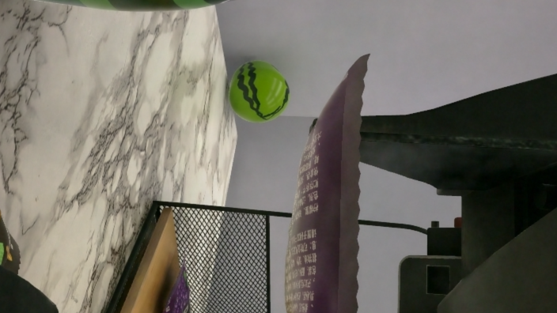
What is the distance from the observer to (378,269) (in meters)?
0.768

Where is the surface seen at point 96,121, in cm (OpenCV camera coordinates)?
(-11.4, -2.2, 37.7)

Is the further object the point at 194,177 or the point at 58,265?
the point at 194,177

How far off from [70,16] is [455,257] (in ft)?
0.790

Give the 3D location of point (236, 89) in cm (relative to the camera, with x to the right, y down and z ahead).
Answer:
(-5.4, -8.6, 76.9)

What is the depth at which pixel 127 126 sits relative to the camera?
432 mm

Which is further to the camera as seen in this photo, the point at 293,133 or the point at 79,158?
the point at 293,133

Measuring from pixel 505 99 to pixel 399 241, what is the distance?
642 millimetres

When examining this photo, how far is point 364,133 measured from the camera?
0.529 feet

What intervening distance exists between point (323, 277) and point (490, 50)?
2.365ft

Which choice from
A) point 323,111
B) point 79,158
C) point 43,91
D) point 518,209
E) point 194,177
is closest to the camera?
point 323,111

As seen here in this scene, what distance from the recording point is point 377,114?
2.943 feet

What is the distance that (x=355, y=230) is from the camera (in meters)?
0.109

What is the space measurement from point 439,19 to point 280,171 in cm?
30.2

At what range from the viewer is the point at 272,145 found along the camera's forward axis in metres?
0.890

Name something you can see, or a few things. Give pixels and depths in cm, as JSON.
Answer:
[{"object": "green watermelon ball", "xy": [255, 98], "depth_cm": 76.2}, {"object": "purple snack packet", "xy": [330, 228], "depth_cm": 12.1}, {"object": "shelf", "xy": [162, 263], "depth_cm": 47.9}]

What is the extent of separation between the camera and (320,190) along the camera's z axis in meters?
0.127

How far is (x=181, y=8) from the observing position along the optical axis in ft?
0.832
